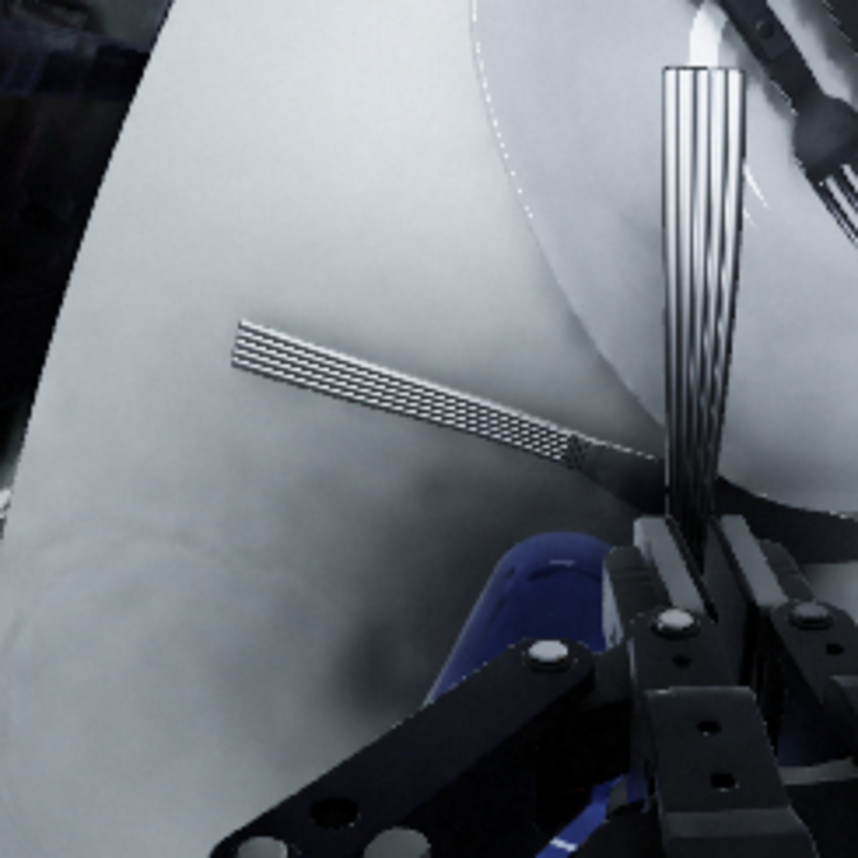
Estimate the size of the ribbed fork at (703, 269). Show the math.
True size ≈ 8.3 cm
Edge pixels: (703, 67), (703, 545)
Size in the image = 545 − 67 = 478 px
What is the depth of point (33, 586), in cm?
30.5
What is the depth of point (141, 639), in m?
0.31
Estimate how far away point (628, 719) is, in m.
0.12
